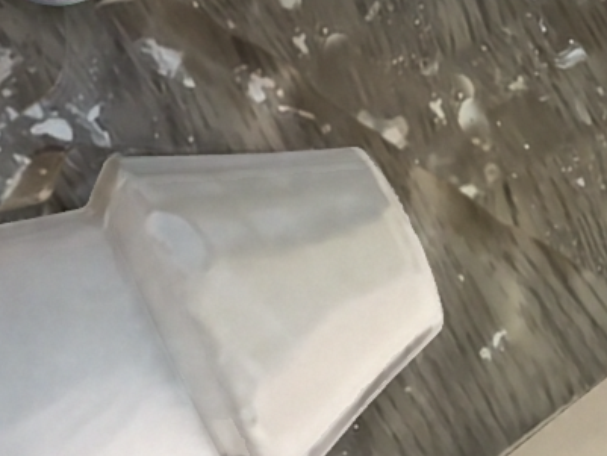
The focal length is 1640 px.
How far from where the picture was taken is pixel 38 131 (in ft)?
1.45

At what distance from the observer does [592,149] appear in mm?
475

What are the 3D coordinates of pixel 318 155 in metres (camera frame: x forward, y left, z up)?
(0.412, -0.004, 0.018)

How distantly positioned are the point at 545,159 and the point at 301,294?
0.12m

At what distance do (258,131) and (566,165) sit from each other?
9.2 cm

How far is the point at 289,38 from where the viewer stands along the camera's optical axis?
17.87 inches

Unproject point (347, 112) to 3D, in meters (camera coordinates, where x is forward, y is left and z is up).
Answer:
(0.459, -0.012, 0.032)

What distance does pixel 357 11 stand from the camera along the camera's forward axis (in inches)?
18.01

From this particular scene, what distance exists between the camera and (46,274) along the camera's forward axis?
38.1 cm

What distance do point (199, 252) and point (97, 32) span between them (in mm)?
91

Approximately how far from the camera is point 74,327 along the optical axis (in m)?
0.38

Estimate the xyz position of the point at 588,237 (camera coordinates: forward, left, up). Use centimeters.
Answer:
(47.6, -8.4, -0.3)

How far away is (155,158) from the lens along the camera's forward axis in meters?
0.41

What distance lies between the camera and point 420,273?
1.323 ft

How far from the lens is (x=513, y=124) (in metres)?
0.47
